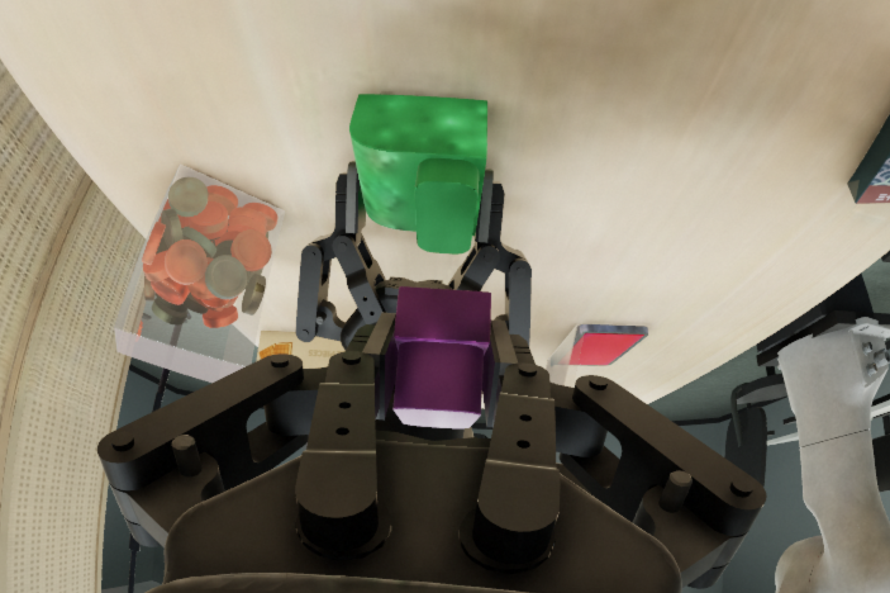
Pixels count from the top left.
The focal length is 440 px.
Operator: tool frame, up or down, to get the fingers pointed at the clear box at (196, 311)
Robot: Down.
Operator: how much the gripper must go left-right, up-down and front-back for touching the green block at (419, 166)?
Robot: 0.011 m to the left, 0.061 m up, 0.050 m forward.
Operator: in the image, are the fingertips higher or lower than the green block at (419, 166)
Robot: Lower.
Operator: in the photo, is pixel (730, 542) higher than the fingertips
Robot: No.
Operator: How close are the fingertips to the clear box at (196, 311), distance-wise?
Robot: 0.159 m.
